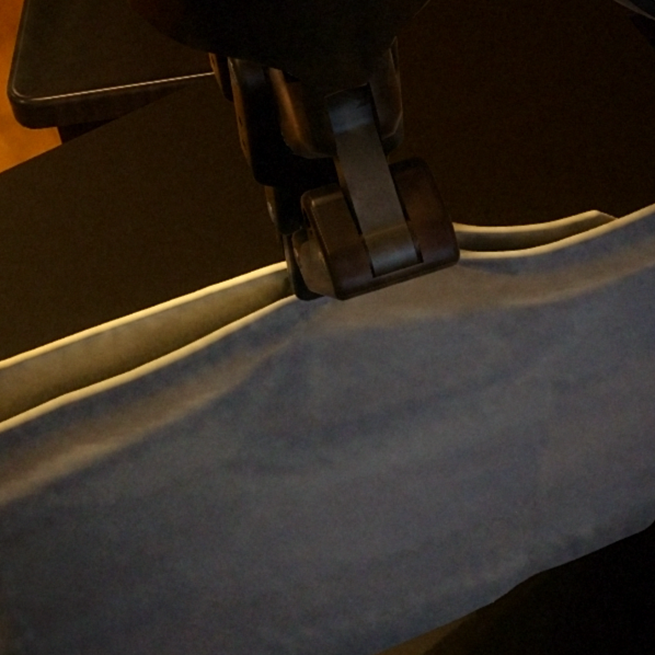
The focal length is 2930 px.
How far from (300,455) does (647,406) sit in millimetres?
98

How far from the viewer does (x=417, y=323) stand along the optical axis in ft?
2.330

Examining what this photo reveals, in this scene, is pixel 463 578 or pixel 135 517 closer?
pixel 135 517

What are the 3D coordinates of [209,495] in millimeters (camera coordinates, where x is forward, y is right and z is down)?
(726, -29, 42)

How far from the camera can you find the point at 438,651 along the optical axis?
35.27 inches

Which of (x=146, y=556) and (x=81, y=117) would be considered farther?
(x=81, y=117)

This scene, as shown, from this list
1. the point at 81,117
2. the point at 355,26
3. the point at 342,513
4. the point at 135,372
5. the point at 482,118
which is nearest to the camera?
the point at 355,26

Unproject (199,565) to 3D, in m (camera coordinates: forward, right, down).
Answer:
(0.745, -0.032, 0.061)

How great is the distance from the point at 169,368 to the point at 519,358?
0.091 meters

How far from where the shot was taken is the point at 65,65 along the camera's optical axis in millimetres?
1475

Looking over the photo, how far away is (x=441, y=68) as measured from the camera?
1045mm

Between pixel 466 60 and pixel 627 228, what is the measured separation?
34.6 centimetres

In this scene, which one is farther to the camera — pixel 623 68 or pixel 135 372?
pixel 623 68

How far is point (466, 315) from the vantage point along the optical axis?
2.337 feet

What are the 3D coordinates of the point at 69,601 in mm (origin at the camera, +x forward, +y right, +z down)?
(734, -65, 69)

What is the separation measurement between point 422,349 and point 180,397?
6.2 cm

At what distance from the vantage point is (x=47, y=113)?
1469mm

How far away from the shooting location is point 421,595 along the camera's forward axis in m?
0.792

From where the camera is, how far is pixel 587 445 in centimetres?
76.8

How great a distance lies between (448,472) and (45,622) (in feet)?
0.360

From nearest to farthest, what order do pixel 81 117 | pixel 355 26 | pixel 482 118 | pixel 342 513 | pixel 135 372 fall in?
pixel 355 26 < pixel 135 372 < pixel 342 513 < pixel 482 118 < pixel 81 117

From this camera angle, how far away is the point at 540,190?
1.004m

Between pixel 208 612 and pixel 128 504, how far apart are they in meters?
0.059
